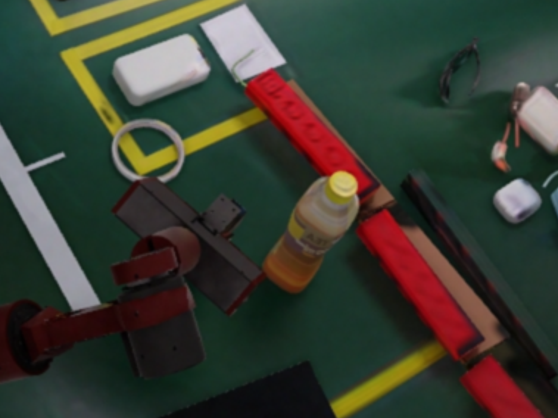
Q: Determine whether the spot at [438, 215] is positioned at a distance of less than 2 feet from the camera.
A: nope
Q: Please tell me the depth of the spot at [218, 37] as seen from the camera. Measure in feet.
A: The distance from the camera to the spot at [218, 37] comes out to 4.9 feet.
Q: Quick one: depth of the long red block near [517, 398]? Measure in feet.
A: The range from the camera to the long red block near [517, 398] is 4.3 feet.
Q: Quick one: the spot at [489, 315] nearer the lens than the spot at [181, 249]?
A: nope
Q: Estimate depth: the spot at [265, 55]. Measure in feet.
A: Relative to the camera, the spot at [265, 55] sits at a depth of 4.9 feet.
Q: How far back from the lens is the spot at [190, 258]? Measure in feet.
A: In this image, the depth of the spot at [190, 258] is roughly 3.4 feet.
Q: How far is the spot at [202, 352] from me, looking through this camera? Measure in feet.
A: Along the camera's viewing axis, the spot at [202, 352] is 3.1 feet out.
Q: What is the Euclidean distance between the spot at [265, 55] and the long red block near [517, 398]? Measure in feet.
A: In the real scene, the spot at [265, 55] and the long red block near [517, 398] are separated by 1.8 feet, point to point.
